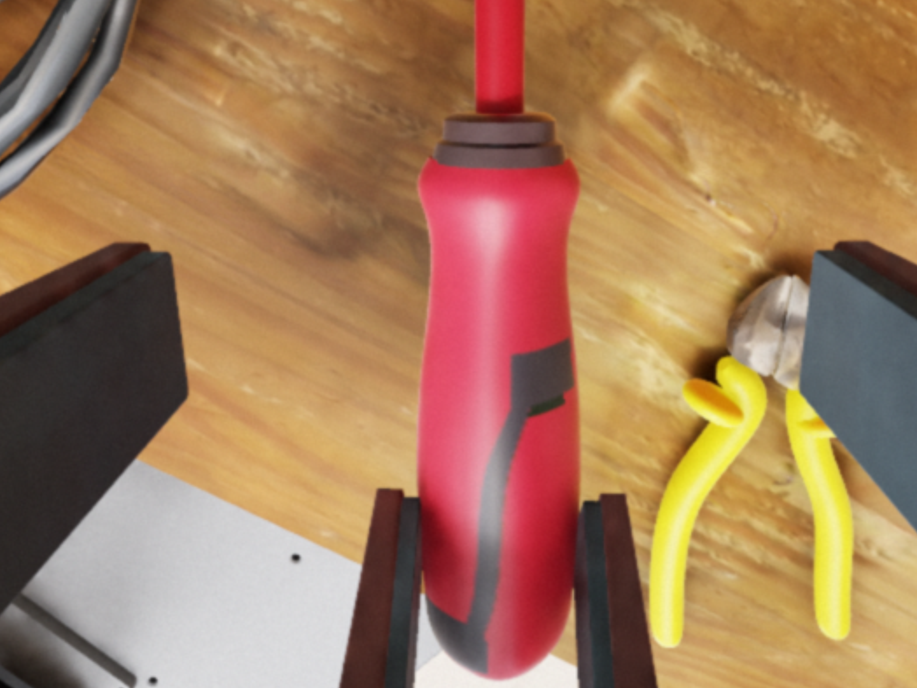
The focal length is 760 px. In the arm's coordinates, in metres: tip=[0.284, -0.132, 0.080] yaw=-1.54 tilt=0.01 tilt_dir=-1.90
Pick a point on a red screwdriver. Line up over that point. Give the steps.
Red screwdriver: pixel (473, 205)
Where the gripper would land: (496, 272)
Error right in the picture ≈ -0.004 m
Error up in the picture ≈ 0.011 m
Picture right, in the arm's axes = (cos(yaw), sin(yaw)) = (cos(-1.54), sin(-1.54)) = (0.031, -1.000)
Picture up, in the arm's axes = (-sin(yaw), cos(yaw)) = (1.000, 0.031)
Move = error right · picture right + error up · picture up = -0.004 · (0.031, -1.000) + 0.011 · (1.000, 0.031) = (0.011, 0.004) m
Goal = tip + move = (0.284, -0.132) + (0.011, 0.004) = (0.295, -0.128) m
Length of the move = √(0.011² + 0.004²) = 0.012 m
Lined up before moving (within 0.02 m)? 0.012 < 0.02, so yes
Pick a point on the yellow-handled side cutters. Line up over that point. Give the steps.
Yellow-handled side cutters: pixel (739, 408)
Where the gripper would land: (496, 272)
Error right in the picture ≈ 0.088 m
Error up in the picture ≈ -0.096 m
Picture right, in the arm's axes = (cos(yaw), sin(yaw)) = (cos(-1.54), sin(-1.54)) = (0.031, -1.000)
Picture up, in the arm's axes = (-sin(yaw), cos(yaw)) = (1.000, 0.031)
Move = error right · picture right + error up · picture up = 0.088 · (0.031, -1.000) + (-0.096) · (1.000, 0.031) = (-0.093, -0.091) m
Goal = tip + move = (0.284, -0.132) + (-0.093, -0.091) = (0.191, -0.223) m
Length of the move = √((-0.093)² + (-0.091)²) = 0.130 m
Lined up before moving (within 0.02 m)? 0.130 ≥ 0.02, so no
